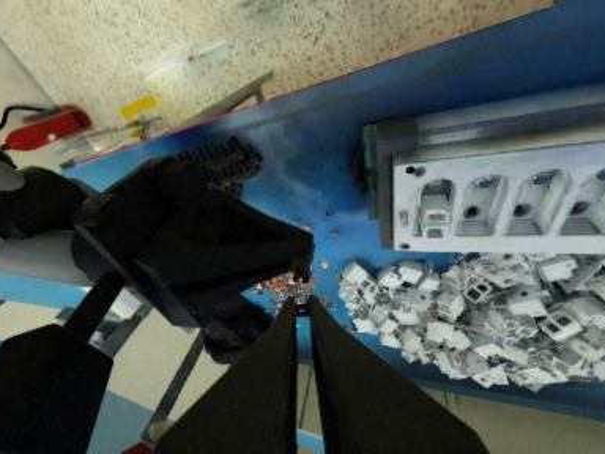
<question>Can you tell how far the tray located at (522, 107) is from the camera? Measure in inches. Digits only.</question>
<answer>5.9</answer>
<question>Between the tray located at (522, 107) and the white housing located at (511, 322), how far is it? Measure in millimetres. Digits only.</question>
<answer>226</answer>
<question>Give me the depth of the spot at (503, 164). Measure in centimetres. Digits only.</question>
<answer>14.2</answer>
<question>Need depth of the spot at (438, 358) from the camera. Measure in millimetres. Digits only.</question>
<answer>289</answer>
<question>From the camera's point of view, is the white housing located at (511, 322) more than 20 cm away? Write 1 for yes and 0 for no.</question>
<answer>1</answer>
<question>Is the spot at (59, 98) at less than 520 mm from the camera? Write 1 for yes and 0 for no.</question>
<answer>0</answer>
